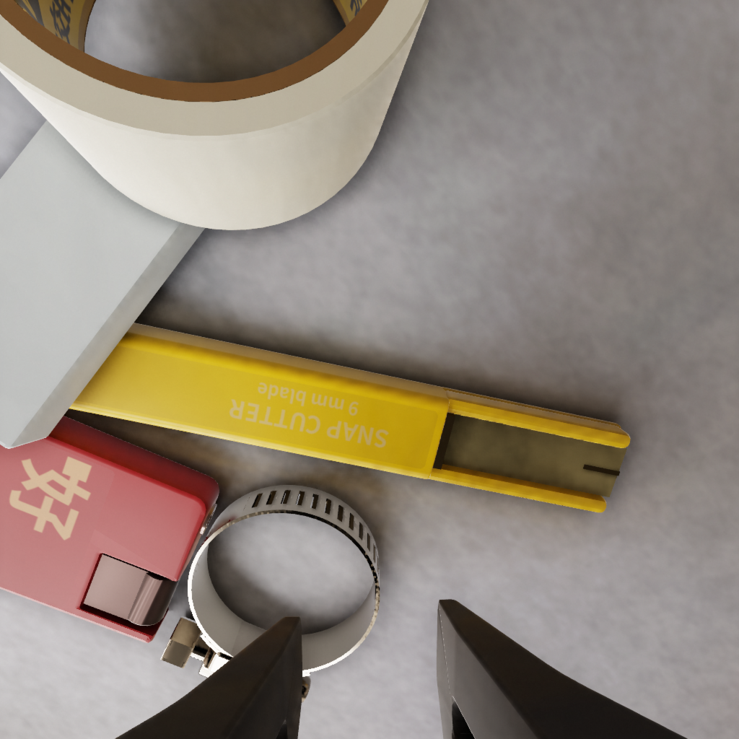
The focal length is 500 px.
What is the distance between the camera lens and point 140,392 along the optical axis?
84 millimetres

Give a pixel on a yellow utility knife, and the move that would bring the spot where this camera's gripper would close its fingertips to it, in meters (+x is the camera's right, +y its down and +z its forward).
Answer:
(333, 408), offset (-0.006, -0.039, 0.002)

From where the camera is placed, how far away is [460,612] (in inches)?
2.83

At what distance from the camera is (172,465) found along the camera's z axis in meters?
0.094

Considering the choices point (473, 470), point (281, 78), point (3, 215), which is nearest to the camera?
point (281, 78)

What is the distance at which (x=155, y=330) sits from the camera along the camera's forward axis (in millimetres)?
87

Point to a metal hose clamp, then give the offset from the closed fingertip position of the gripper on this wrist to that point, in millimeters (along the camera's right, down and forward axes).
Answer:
(320,654), offset (-10, 11, 17)

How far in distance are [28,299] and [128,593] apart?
58mm

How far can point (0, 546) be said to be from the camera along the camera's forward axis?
9.1 cm

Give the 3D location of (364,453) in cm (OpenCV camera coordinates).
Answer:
(-0.1, 1.5, 8.7)

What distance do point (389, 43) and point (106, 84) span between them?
0.026 m

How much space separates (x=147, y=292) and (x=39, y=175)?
21 mm

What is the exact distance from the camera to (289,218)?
0.074m

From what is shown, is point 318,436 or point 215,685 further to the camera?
point 318,436

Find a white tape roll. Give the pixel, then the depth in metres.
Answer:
[205, 134], 0.045 metres

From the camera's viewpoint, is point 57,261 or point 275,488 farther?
point 275,488

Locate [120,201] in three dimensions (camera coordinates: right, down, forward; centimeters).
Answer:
(-3.6, -2.4, 7.2)

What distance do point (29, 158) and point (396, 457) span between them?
71mm

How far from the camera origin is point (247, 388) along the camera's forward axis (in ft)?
0.276

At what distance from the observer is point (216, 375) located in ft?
0.274
